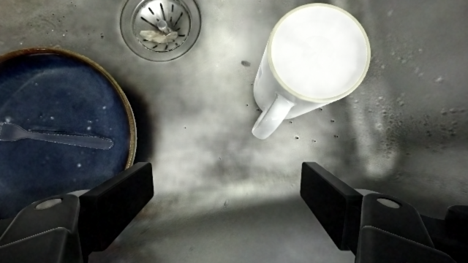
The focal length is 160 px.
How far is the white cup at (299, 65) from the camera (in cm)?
12.6
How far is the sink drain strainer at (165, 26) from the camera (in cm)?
23.9
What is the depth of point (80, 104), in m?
0.199
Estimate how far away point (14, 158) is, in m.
0.193
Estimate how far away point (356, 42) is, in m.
0.126
